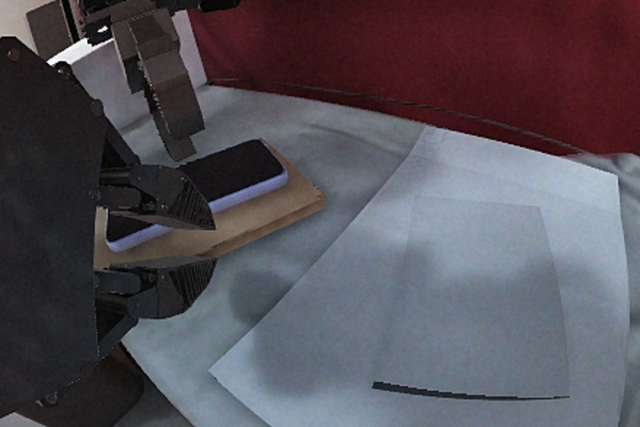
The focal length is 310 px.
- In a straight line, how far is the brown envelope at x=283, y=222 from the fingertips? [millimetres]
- ~77 mm
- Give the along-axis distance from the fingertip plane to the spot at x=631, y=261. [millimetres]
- ~22 mm
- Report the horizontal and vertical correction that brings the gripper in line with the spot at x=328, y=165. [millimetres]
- Right by 70 mm, up by 75 mm
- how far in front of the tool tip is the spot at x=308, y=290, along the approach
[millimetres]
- ~21 mm
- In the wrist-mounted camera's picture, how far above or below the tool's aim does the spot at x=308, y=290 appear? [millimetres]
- Down by 28 mm
